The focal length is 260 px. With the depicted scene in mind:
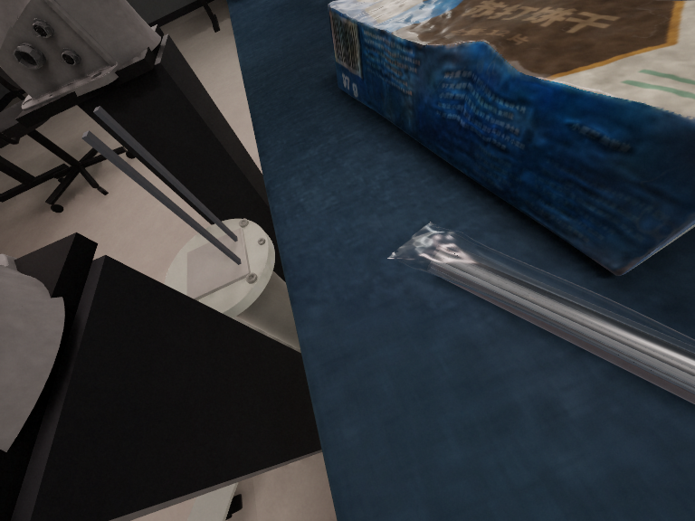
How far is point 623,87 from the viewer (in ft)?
0.214

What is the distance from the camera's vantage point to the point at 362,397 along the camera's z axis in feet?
0.293

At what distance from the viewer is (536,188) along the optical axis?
3.74 inches

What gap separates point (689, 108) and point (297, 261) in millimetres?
126

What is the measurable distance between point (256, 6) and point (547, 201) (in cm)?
50.4

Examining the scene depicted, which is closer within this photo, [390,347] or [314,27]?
[390,347]

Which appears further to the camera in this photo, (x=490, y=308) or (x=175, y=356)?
(x=175, y=356)

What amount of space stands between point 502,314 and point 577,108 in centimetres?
6.5

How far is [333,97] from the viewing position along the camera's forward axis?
196 mm

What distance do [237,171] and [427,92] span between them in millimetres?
504

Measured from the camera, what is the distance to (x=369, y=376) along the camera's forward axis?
0.302 feet

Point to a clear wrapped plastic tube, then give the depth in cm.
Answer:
(625, 345), 7.0 cm

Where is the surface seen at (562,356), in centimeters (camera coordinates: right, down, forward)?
(6.7, 3.0, 8.1)

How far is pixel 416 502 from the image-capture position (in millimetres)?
73

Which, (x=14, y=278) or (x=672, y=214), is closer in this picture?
(x=672, y=214)

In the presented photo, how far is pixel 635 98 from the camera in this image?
6.2 cm

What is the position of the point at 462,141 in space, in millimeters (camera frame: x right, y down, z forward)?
(51, -52, 114)

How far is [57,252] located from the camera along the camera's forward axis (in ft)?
0.533
